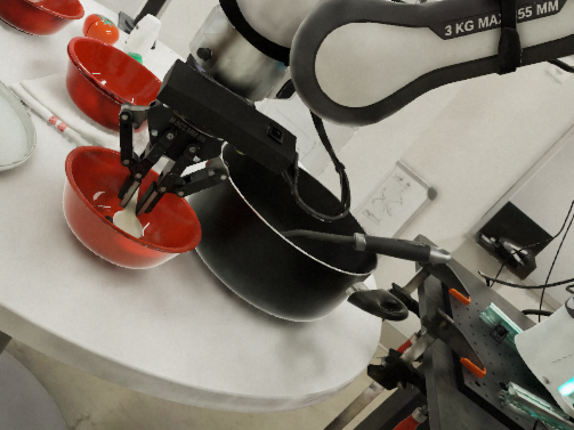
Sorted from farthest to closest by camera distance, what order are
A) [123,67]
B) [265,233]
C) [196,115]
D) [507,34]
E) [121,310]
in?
[123,67] → [265,233] → [121,310] → [196,115] → [507,34]

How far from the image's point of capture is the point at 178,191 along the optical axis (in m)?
0.75

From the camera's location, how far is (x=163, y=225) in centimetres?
82.1

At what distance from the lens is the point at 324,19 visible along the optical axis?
0.56 meters

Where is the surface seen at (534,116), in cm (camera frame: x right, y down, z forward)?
(80.9, -32.0, 243.4)

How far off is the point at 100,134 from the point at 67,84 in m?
0.10

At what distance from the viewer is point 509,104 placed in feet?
8.01

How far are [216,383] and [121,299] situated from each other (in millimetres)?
124

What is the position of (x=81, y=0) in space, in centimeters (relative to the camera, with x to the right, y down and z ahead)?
(-36.4, -38.0, 130.3)

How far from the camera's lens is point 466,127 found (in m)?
2.49

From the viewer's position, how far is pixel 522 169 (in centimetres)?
248.8

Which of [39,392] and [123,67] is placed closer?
[123,67]

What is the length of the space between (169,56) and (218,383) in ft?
2.73

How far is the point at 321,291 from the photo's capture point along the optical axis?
840 millimetres

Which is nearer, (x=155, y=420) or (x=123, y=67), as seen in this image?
(x=123, y=67)

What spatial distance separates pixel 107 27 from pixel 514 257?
5.661ft

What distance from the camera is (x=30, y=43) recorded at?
3.370 ft
